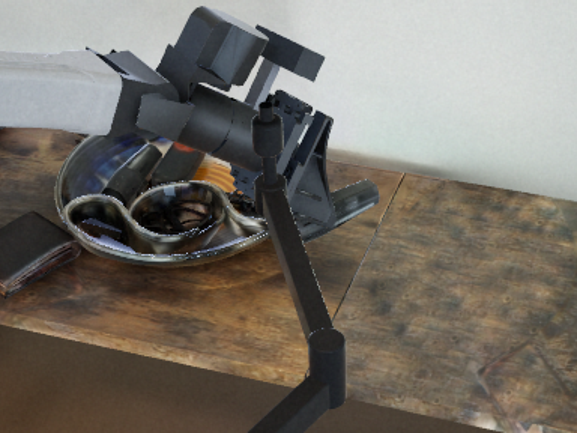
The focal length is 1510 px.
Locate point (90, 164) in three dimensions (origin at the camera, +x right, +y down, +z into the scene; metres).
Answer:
(-0.220, -0.058, 1.685)

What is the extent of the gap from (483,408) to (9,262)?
0.513 meters

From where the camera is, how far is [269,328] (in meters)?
1.496

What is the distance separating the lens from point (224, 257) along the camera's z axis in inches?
61.31

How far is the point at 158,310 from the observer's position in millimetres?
1524

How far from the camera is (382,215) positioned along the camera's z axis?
1.638m

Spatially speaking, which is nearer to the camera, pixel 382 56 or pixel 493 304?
pixel 493 304

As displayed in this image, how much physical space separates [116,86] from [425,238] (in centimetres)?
47.4

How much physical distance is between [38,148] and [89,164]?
0.367ft

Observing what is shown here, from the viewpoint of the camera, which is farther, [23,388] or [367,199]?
[23,388]

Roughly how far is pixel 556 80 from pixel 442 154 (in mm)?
166

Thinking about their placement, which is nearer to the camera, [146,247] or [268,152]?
[268,152]

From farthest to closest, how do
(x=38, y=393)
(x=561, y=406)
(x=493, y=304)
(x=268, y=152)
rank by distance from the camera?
(x=38, y=393)
(x=493, y=304)
(x=561, y=406)
(x=268, y=152)

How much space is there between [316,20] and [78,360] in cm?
60.6

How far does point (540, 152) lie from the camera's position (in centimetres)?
162.6

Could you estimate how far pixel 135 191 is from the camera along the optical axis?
1.627 meters

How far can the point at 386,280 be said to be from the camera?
1.550m

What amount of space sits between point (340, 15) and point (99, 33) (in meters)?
0.300

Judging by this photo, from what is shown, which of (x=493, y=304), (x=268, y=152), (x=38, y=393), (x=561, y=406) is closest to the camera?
(x=268, y=152)

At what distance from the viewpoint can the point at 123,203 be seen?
161.4 centimetres

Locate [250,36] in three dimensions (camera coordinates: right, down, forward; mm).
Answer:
(-33, -156, 1316)

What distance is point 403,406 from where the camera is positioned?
1421 mm

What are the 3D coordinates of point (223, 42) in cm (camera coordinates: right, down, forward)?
(-5.7, -15.1, 131.5)
